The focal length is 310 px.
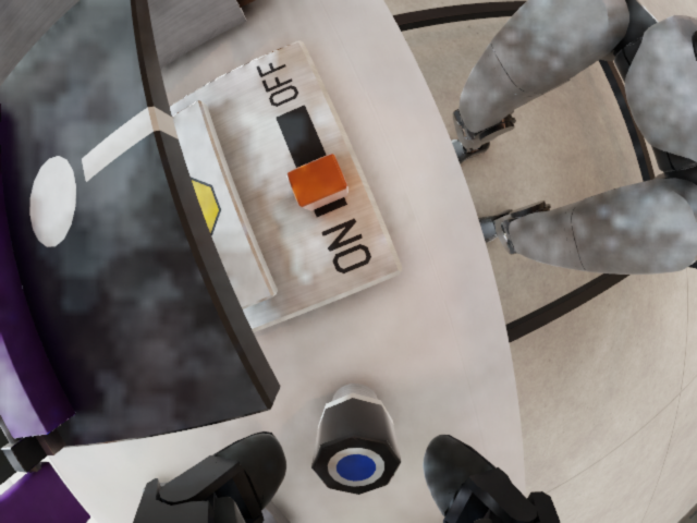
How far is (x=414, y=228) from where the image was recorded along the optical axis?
137 millimetres

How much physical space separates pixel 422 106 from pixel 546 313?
84.2 centimetres

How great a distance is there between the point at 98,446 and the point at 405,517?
8.92 inches

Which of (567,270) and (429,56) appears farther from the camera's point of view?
(567,270)

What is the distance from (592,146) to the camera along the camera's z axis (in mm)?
829

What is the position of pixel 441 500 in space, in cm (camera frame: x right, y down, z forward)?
(3.2, 8.1, 8.3)

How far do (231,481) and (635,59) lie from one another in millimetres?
394

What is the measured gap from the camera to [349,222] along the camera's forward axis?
11.2 cm

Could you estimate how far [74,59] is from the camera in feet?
0.126

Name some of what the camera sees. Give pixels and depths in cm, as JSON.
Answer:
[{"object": "black octagonal cylinder", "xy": [364, 466], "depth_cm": 9.5}]

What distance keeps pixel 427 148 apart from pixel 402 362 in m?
0.100

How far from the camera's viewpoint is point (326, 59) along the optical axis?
129 millimetres

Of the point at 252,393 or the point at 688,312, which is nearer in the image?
the point at 252,393

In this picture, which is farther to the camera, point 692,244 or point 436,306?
point 692,244

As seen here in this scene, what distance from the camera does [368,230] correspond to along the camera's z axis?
112 millimetres

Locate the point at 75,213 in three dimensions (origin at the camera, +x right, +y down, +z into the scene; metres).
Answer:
(-0.050, -0.009, 0.042)

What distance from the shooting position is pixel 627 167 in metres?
0.831

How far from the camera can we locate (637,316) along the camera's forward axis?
2.920 ft
